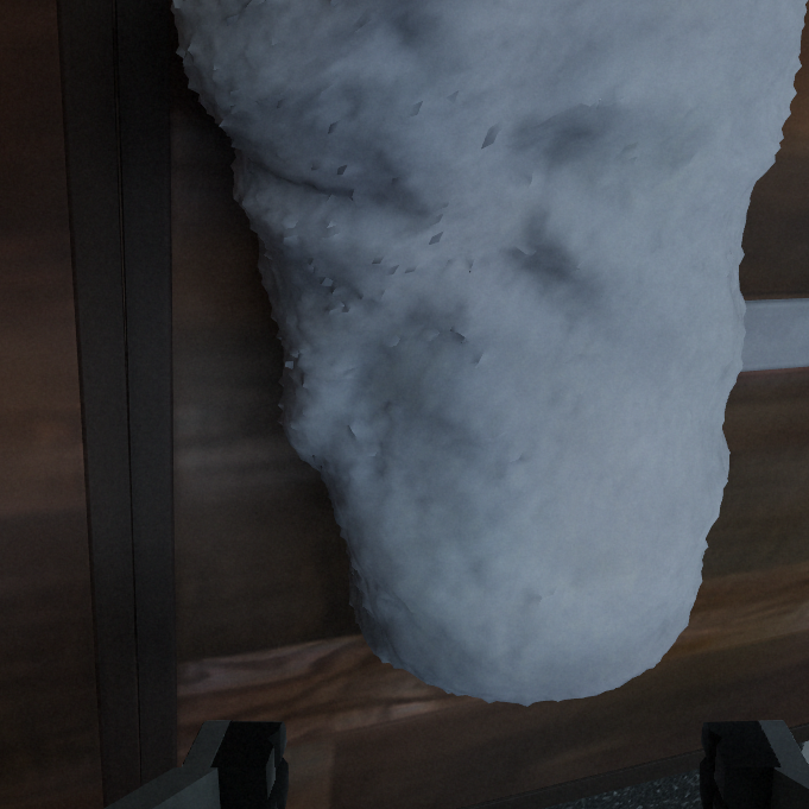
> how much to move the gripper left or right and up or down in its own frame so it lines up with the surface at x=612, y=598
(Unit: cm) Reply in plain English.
Shift 2.6 cm right and 1.7 cm up.
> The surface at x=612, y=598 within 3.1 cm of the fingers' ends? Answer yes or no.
No
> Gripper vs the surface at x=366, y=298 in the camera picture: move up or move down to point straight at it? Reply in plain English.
Looks like up.
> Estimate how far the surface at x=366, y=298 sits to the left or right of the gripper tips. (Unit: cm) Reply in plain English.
Roughly 2.4 cm left for the surface at x=366, y=298.
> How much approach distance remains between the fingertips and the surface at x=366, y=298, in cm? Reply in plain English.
Roughly 1.8 cm ahead of the tips.
